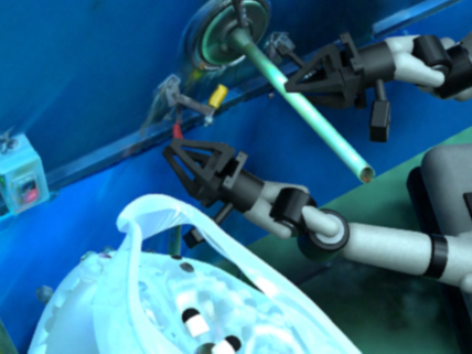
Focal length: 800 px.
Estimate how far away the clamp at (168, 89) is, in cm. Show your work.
True size: about 4.7 cm
Endpoints: (168, 106), (169, 75)
Size in pixels = sqrt((169 - 168)^2 + (106 - 75)^2) = 31 px
Depth = focal length * true size / size in pixels = 800 * 4.7 / 31 = 121.3 cm
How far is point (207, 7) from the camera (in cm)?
112.2
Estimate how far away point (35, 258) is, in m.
1.291
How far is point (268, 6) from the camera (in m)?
1.180
